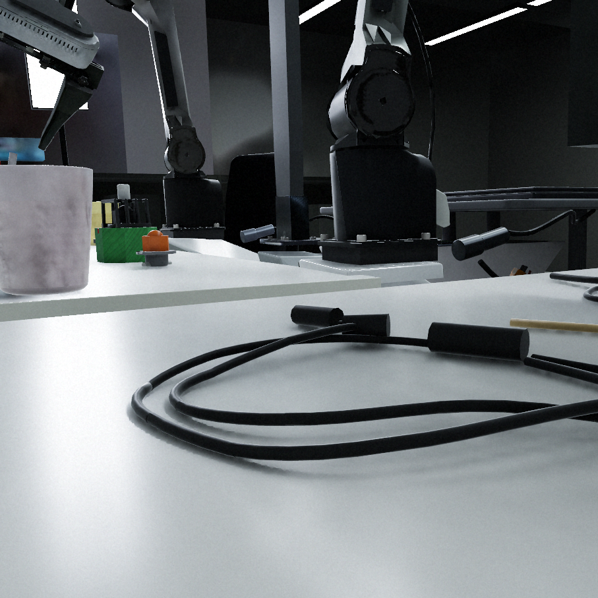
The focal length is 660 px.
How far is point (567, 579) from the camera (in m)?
0.10
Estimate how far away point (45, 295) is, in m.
0.44
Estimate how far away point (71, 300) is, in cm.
42.6
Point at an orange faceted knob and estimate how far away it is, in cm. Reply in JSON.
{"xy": [159, 244], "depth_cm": 68.7}
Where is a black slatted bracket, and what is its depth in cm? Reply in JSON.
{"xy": [124, 191], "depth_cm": 77.4}
